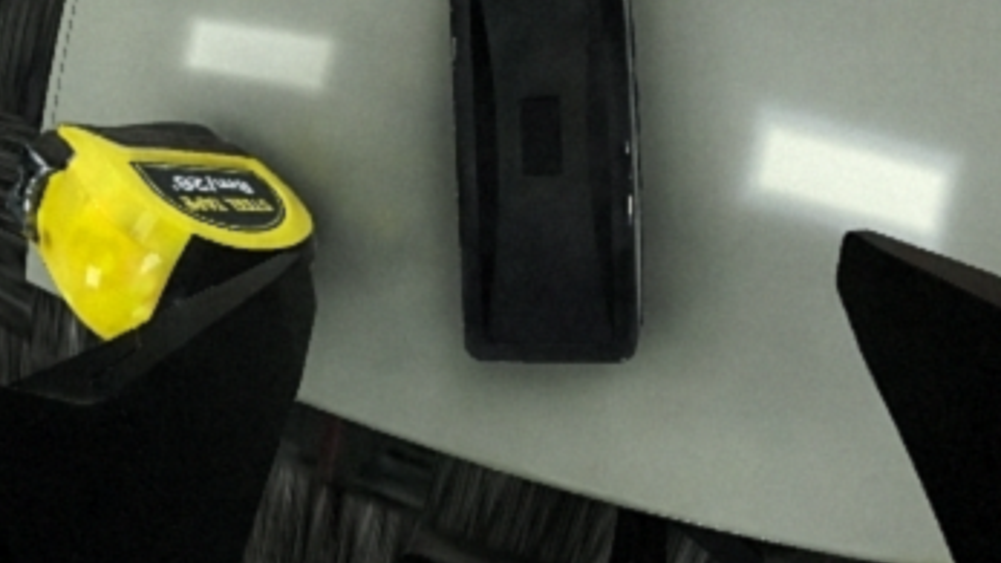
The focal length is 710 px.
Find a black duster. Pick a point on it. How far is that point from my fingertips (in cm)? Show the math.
Where the fingertips would meet: at (583, 276), depth ≈ 10.9 cm
Black duster: at (552, 137), depth ≈ 18.5 cm
Forward = object depth - fingertip depth = 18.5 - 10.9 = 7.6 cm
Right of the fingertips ≈ 0.4 cm
Down from the fingertips ≈ -3.0 cm
Distance = √(forward² + right² + down²) = √(7.6² + 0.4² + (-3.0)²) = 8.2 cm
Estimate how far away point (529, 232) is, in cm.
18.8
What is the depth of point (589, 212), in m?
0.183
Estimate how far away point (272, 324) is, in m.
0.094
